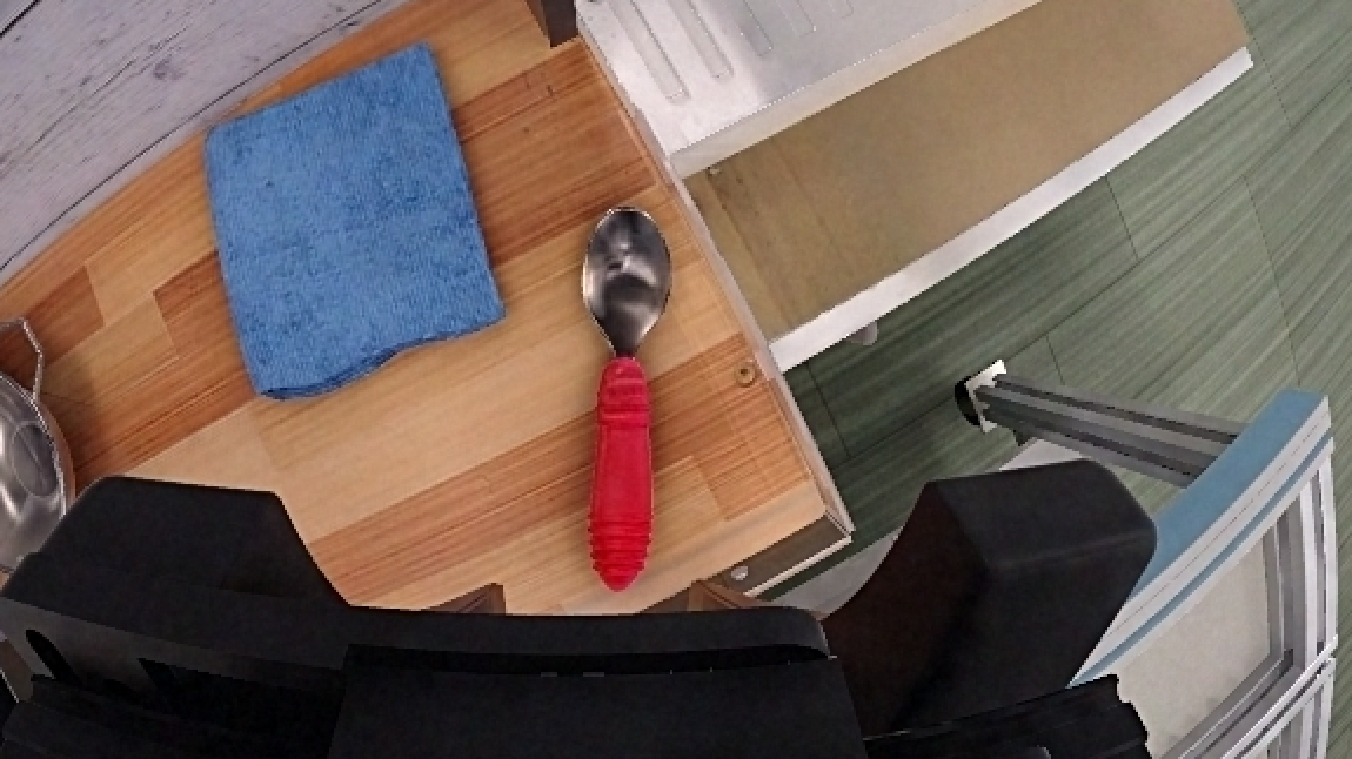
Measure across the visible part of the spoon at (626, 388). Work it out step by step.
Actual span ~ 13.3 cm
Edges: (626, 206), (626, 586)
Apparent span = 586 - 206 = 380 px
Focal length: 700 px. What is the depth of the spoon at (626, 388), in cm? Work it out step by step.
Depth = focal length * actual span / apparent span = 700 * 13.3 / 380 = 24.5 cm
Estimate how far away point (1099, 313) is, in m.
0.739
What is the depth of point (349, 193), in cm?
24.5
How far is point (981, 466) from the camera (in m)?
0.744
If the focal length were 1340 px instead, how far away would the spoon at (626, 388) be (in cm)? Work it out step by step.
Depth = focal length * actual span / apparent span = 1340 * 13.3 / 380 = 46.9 cm
